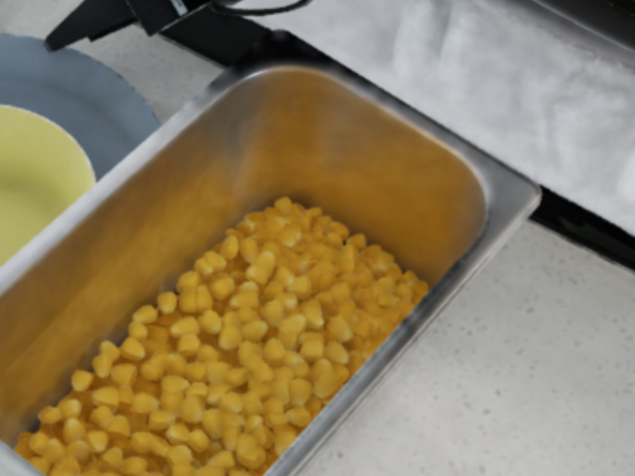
| the long black strip at pixel (606, 238) camera distance | 77.9 cm |
| camera depth of the yellow corn kernels at pixel (276, 327) | 72.1 cm |
| viewer distance to point (313, 82) | 71.4 cm |
| point (200, 159) depth value | 70.5 cm |
| spatial distance point (129, 451) to point (200, 159) | 14.1 cm |
